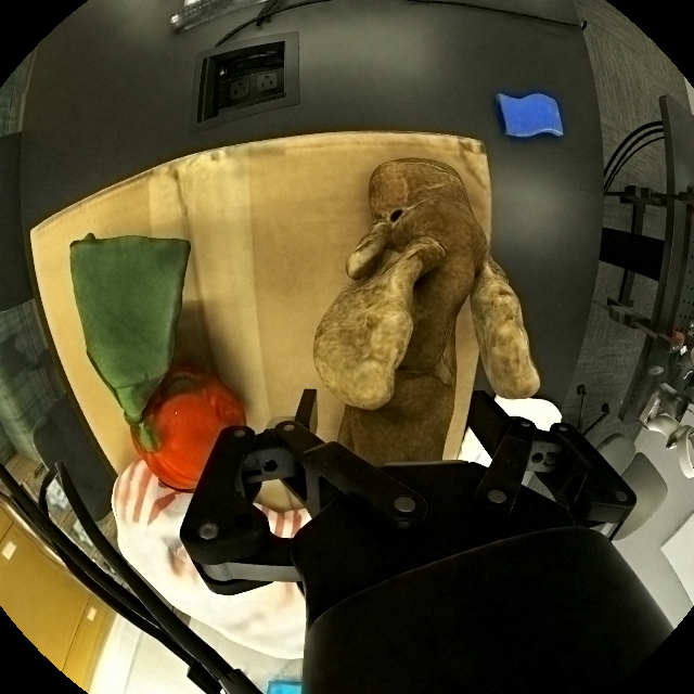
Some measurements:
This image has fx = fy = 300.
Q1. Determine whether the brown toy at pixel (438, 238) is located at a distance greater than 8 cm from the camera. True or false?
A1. true

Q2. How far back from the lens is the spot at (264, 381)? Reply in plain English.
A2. From where the picture was taken, the spot at (264, 381) is about 19.0 cm away.

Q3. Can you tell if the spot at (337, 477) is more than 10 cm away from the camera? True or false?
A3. false

